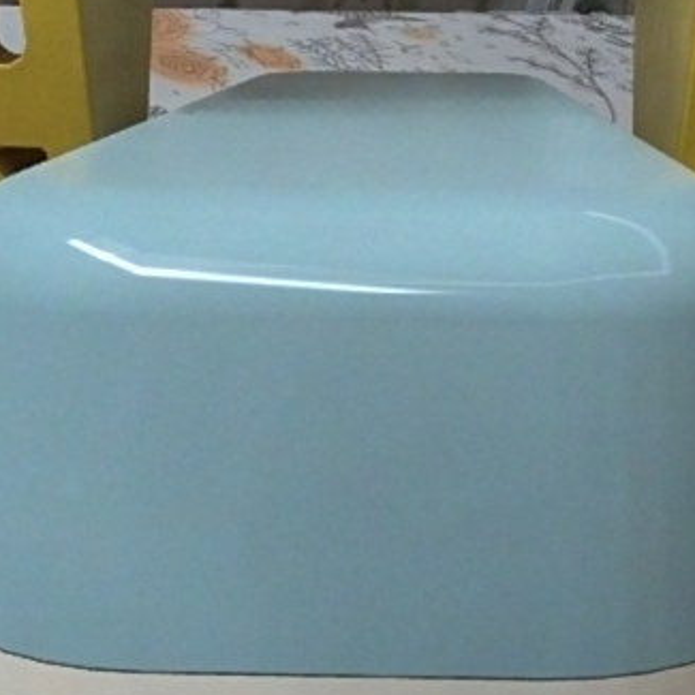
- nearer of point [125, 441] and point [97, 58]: point [125, 441]
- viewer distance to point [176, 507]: 71 mm
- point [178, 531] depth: 72 mm
